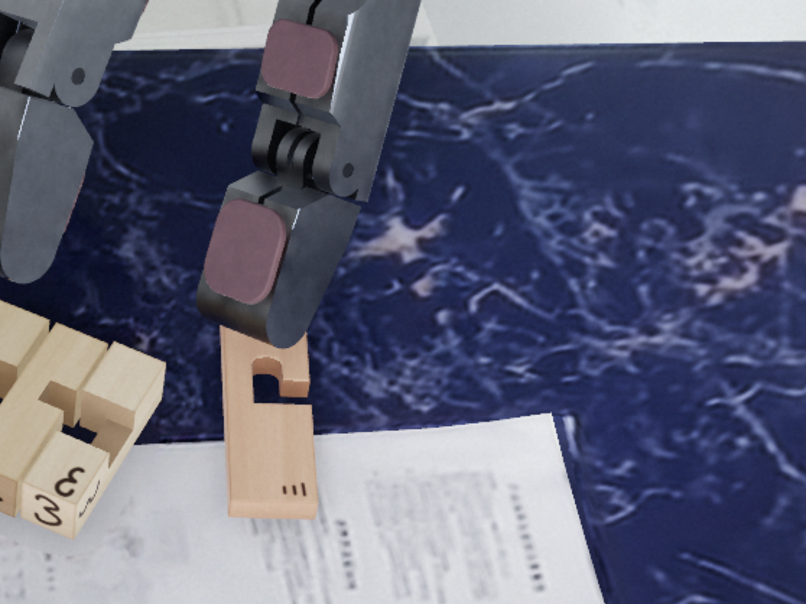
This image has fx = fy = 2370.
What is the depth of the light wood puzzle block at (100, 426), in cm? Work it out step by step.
Real size ≈ 6.8 cm
Edge pixels: (39, 525), (145, 354)
Size in the image = √((145 − 39)² + (525 − 354)²) = 201 px
Distance = focal length × real size ÷ size in the image = 2370 × 6.8 ÷ 201 = 80.2 cm
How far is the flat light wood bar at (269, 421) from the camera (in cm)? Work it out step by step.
Real size ≈ 2.9 cm
Edge pixels: (224, 424), (311, 420)
Size in the image = √((311 − 224)² + (424 − 420)²) = 87 px
Distance = focal length × real size ÷ size in the image = 2370 × 2.9 ÷ 87 = 79.0 cm
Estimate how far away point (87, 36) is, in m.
0.665
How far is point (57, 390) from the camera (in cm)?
76.1
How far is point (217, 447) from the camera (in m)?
0.772
